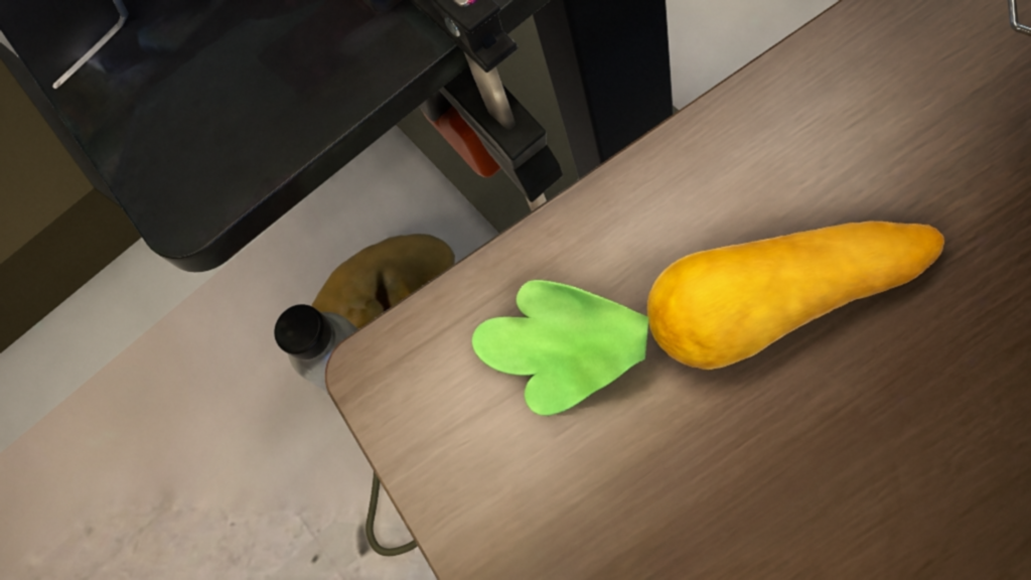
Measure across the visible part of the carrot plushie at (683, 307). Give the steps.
Real size ≈ 17.1 cm
Edges: (485, 363), (942, 235)
Size in the image = √((942 - 485)² + (363 - 235)²) = 475 px
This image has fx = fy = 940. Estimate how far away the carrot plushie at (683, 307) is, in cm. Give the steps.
Depth = focal length × real size / size in the image = 940 × 17.1 / 475 = 33.8 cm
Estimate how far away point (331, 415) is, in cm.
113.3
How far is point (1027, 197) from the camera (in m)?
0.35
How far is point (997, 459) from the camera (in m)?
0.32
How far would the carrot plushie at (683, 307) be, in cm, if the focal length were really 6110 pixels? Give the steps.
Depth = focal length × real size / size in the image = 6110 × 17.1 / 475 = 220.0 cm
